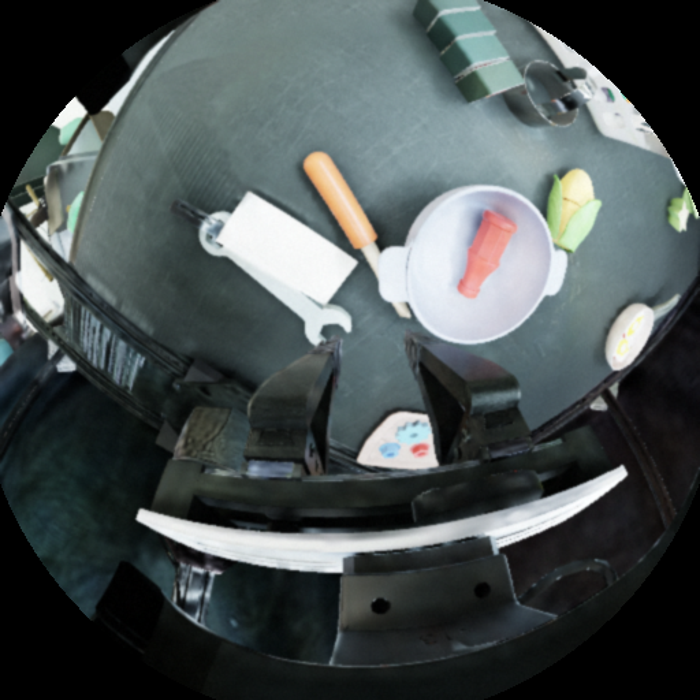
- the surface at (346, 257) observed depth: 199 mm
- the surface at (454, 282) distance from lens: 213 mm
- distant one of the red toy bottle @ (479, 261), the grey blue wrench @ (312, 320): the grey blue wrench
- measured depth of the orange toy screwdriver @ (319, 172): 144 mm
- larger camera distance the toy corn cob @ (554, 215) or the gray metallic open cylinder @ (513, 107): the toy corn cob
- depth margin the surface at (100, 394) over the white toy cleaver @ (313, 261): 112 mm
